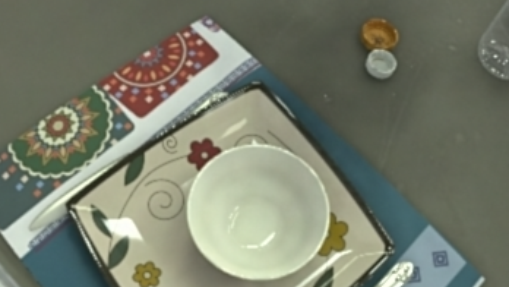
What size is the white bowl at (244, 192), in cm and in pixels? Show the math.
True size ≈ 11.1 cm
Edge pixels: (187, 213), (328, 213)
Size in pixels = 328 - 187 = 141 px
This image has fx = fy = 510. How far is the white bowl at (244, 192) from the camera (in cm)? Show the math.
Depth = focal length * true size / size in pixels = 510 * 11.1 / 141 = 40.1 cm
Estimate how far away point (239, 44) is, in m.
0.52
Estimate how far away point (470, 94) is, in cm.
52.9
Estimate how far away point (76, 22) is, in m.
0.51
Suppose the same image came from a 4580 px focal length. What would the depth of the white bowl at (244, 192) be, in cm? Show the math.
Depth = focal length * true size / size in pixels = 4580 * 11.1 / 141 = 360.6 cm
